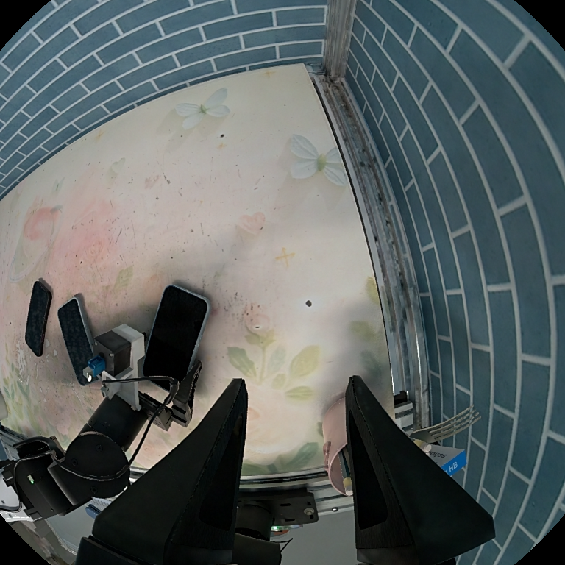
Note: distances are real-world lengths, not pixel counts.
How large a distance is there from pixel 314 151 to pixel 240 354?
310 millimetres

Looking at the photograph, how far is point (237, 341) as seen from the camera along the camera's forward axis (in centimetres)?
32.3

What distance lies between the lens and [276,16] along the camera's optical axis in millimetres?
253

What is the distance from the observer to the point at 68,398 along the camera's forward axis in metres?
0.329

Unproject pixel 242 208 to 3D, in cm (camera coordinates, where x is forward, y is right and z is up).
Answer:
(33.8, -5.6, 10.3)

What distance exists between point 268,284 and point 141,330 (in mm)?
205

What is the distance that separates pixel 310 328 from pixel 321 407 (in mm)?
111

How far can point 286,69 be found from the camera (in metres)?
0.360

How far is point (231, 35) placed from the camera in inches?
11.04

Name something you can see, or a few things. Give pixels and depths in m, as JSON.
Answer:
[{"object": "black phone", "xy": [182, 328], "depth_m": 0.316}, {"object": "fork", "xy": [424, 434], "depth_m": 0.175}]

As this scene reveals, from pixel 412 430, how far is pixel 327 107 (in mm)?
555

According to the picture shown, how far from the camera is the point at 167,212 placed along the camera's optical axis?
0.344 m

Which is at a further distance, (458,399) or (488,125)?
(458,399)

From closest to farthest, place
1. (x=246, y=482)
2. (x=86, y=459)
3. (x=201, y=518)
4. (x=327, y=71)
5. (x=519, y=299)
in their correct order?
(x=201, y=518), (x=86, y=459), (x=519, y=299), (x=246, y=482), (x=327, y=71)

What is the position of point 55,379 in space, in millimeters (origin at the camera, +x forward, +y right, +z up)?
(333, -457, -196)

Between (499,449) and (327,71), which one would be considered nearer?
(499,449)

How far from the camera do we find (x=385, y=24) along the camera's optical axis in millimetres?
182

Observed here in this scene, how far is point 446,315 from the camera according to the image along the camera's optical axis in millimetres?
271
